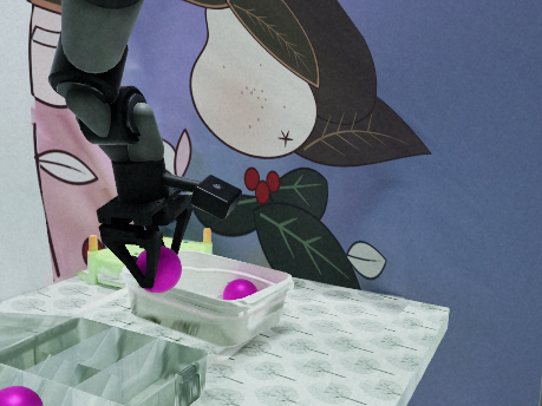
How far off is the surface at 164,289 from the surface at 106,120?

21.4 centimeters

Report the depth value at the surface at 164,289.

67.6 centimeters

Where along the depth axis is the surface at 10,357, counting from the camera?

64.3 centimeters

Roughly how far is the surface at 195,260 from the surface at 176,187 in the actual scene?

35.5 centimeters

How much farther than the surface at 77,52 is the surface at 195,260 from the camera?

48.7 centimeters

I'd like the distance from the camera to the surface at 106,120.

56.1 centimeters

